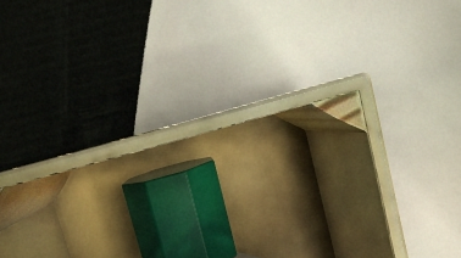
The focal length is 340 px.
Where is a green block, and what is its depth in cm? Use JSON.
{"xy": [192, 191], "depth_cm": 12.0}
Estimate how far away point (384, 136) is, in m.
0.16
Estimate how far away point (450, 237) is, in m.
0.17
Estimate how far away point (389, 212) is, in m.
0.10
